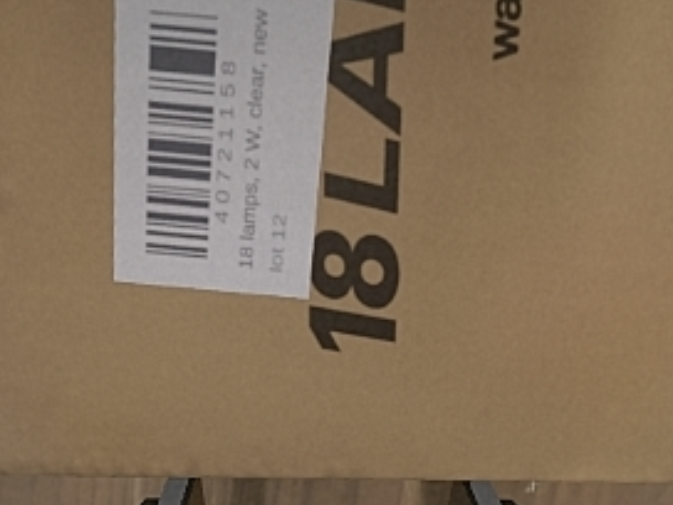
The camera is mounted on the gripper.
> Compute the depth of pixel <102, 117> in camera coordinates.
74 mm.
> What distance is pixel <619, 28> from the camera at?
78 mm.
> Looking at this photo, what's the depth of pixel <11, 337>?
76 mm.
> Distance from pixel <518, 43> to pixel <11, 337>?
98 mm.
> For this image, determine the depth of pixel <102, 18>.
73 mm.
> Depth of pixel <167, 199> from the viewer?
76 mm.
